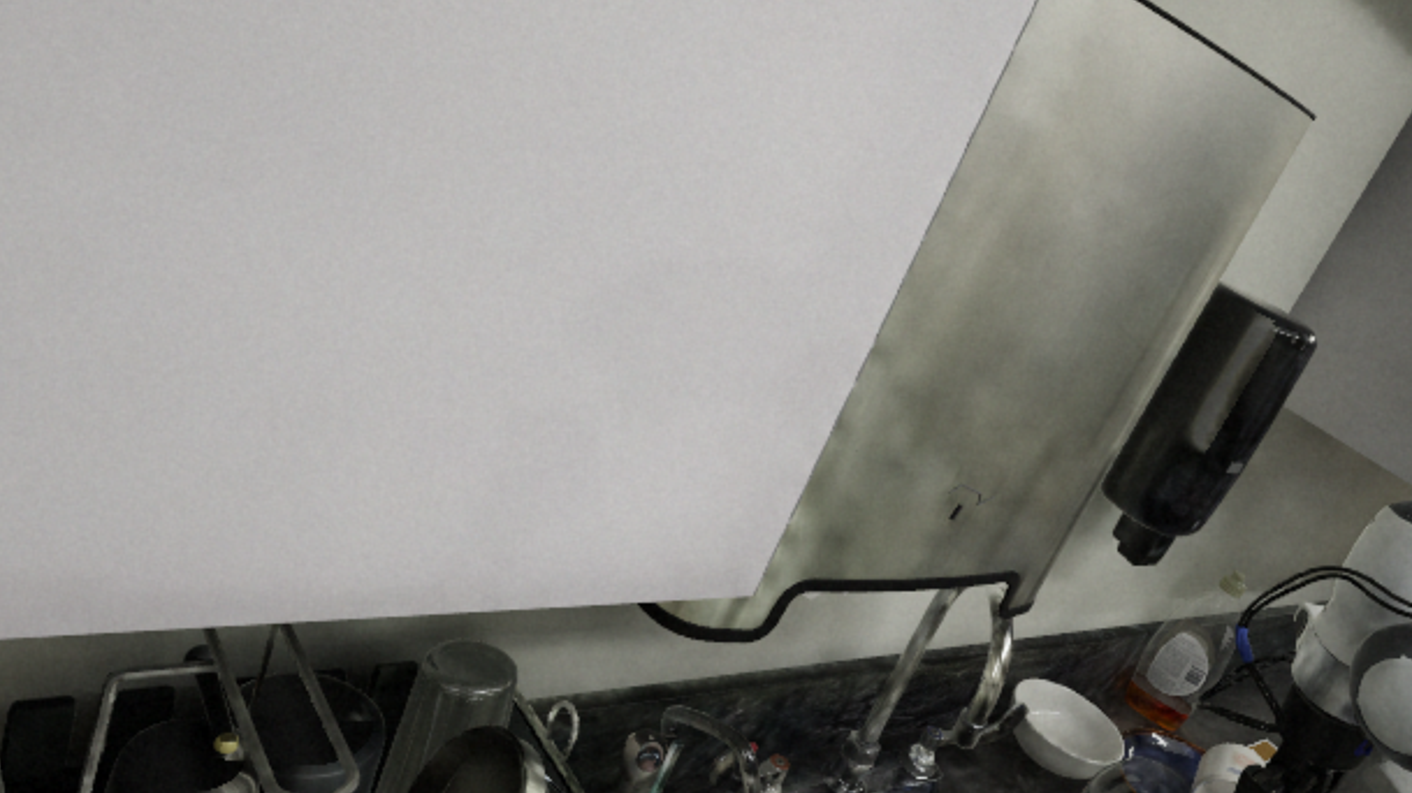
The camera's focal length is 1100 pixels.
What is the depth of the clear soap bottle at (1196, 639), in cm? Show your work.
Physical size ≈ 19.8 cm
Opposite edges: (1147, 718), (1226, 592)
Size in pixels = sqrt((1226 - 1147)^2 + (718 - 592)^2) = 149 px
Distance from the camera = focal length * physical size / size in pixels = 1100 * 19.8 / 149 = 146.2 cm
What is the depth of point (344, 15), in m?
0.206
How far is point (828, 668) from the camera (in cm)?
103.9
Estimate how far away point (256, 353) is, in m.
0.230
